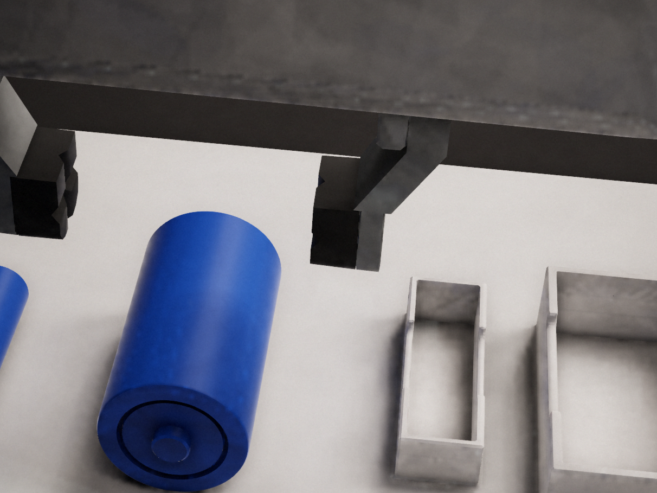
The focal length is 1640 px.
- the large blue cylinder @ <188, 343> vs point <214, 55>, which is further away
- That's the large blue cylinder @ <188, 343>.
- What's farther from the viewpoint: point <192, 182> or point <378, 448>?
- Looks like point <192, 182>.
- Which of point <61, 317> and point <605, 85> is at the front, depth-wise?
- Point <605, 85>, it seems.
